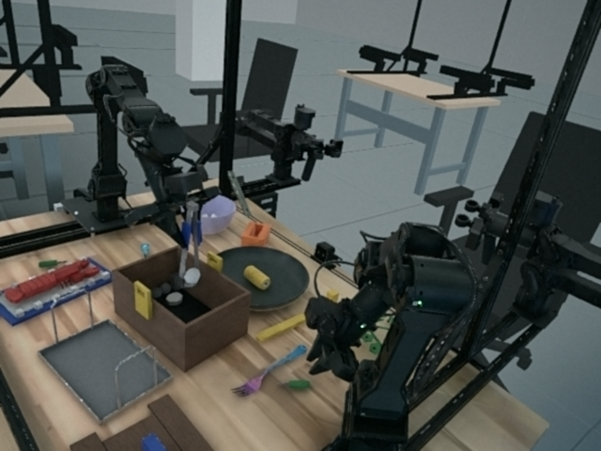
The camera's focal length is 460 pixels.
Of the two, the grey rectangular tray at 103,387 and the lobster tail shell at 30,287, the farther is the lobster tail shell.
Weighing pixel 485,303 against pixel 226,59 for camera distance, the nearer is pixel 485,303.
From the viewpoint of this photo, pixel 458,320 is 49.3 centimeters away.
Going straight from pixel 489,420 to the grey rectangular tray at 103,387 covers 68.3 centimeters.
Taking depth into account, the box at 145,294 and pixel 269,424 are 31.5 centimeters apart.
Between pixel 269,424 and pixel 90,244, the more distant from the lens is pixel 90,244.
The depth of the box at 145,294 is 83.4 centimeters.
